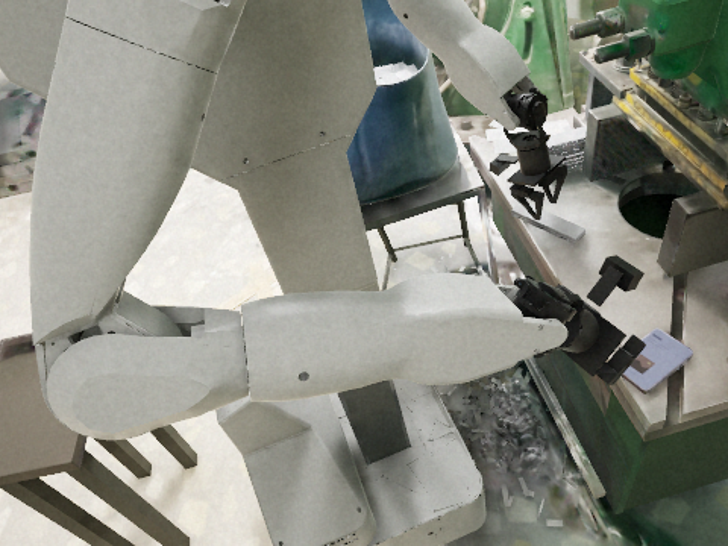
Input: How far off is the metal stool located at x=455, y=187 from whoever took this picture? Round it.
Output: approximately 156 centimeters
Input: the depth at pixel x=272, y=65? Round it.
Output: approximately 67 centimeters
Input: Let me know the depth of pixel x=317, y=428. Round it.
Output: approximately 131 centimeters
